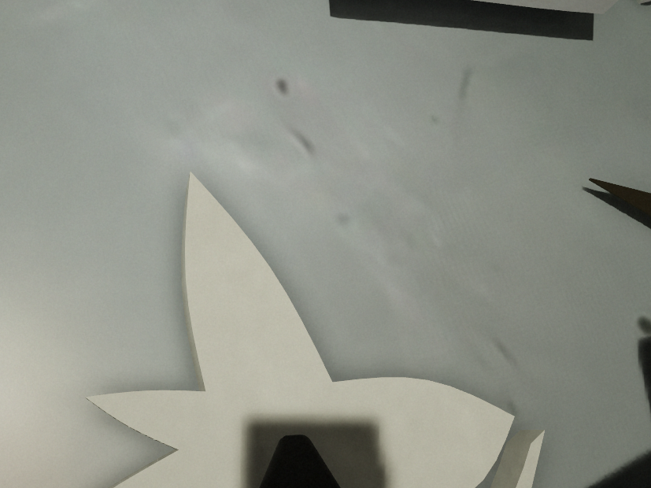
The depth of the white foam offcut near 511,481 is 12.9 centimetres.
The point at 297,396 lies at roughly 11.7 centimetres from the camera.
Given the point at 190,324 and the point at 322,477, the farther one from the lens is the point at 190,324.
